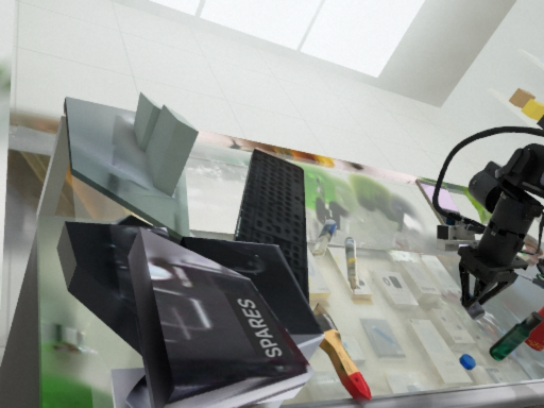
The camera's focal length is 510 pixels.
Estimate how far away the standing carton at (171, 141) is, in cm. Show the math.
Real size: about 12.8 cm
Opposite edges: (153, 186), (182, 115)
Size in the image = sqrt((182 - 153)^2 + (186 - 115)^2) = 77 px
Depth = focal length * real size / size in the image = 510 * 12.8 / 77 = 84.8 cm
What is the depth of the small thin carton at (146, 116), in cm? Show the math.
Real size: about 9.1 cm
Opposite edges: (140, 149), (151, 98)
Size in the image = sqrt((151 - 140)^2 + (149 - 98)^2) = 52 px
Depth = focal length * real size / size in the image = 510 * 9.1 / 52 = 89.2 cm
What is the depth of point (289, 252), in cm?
85.6
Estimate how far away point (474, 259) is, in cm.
79.3
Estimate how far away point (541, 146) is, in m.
0.737
